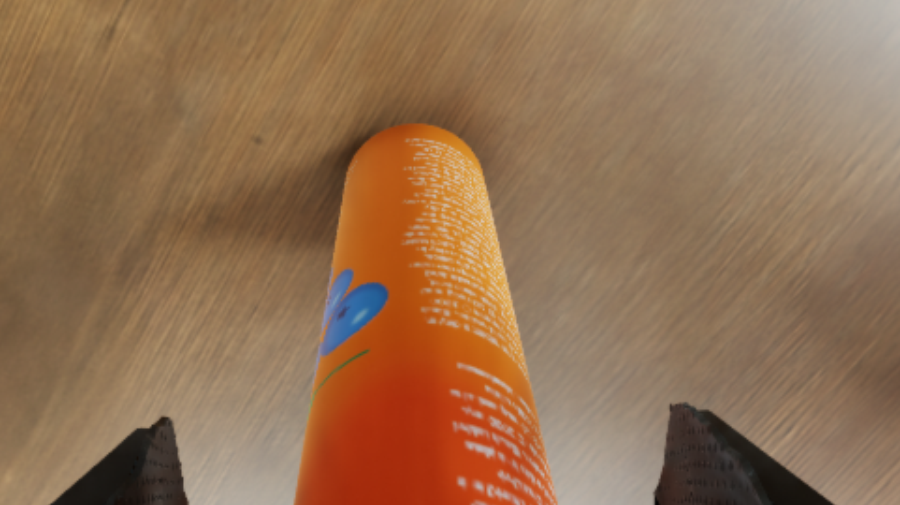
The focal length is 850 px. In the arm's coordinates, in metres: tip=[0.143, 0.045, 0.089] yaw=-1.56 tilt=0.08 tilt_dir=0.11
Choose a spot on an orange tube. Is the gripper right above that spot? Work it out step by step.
Orange tube: at (418, 317)
Where the gripper would land: (413, 190)
Gap right in the picture: about 0.000 m
Gap up in the picture: about 0.014 m, ignoring height (the point only appears below the landing spot because of the viewpoint)
Picture right, in the arm's axes = (cos(yaw), sin(yaw)) = (cos(-1.56), sin(-1.56)) = (0.011, -1.000)
Picture up, in the arm's axes = (-sin(yaw), cos(yaw)) = (1.000, 0.011)
Move = gap right * picture right + gap up * picture up = 0.000 * (0.011, -1.000) + 0.014 * (1.000, 0.011) = (0.014, 0.000) m
New position = tip + move = (0.143, 0.045) + (0.014, 0.000) = (0.157, 0.045) m
Distance to move = sqrt(0.014^2 + 0.000^2) = 0.014 m
Lined up (within 0.02 m)? 0.014 < 0.02, so yes
